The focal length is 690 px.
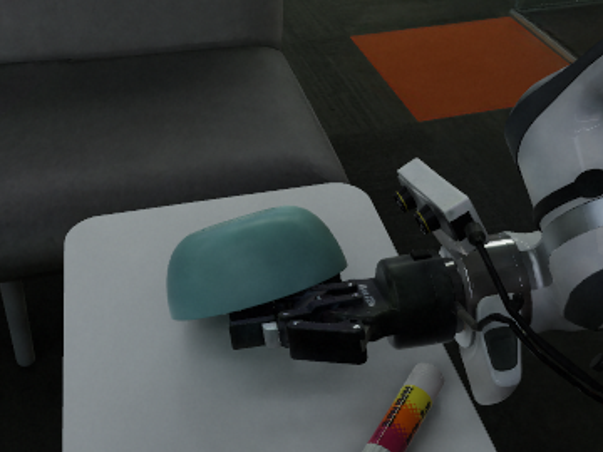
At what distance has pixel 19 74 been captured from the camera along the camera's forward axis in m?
1.409

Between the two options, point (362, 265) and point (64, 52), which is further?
point (64, 52)

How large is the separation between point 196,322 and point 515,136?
1.135ft

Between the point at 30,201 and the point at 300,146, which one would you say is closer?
the point at 30,201

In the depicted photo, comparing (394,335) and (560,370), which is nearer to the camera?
(560,370)

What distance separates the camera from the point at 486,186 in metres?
1.896

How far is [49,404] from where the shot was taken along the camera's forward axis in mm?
1319

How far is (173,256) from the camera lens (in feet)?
1.998

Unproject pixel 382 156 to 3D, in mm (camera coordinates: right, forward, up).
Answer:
(228, 1978, 196)

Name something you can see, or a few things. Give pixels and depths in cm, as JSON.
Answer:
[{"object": "multicoloured glue stick", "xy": [414, 409], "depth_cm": 58.7}, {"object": "grey lounge chair", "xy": [96, 99], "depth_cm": 132.1}, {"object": "teal bowl", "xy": [245, 248], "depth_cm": 56.5}]

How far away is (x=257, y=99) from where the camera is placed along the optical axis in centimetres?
134.4

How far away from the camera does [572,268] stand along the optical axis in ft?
1.547

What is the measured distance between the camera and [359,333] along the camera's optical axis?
1.627 feet

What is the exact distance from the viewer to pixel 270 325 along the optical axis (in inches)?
20.97

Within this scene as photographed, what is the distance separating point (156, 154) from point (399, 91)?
1.239 meters

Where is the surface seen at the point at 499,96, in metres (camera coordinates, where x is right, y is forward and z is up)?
(0.630, 2.250, 0.412)

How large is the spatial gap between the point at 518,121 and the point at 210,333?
1.128 feet

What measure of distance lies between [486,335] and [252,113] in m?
0.870
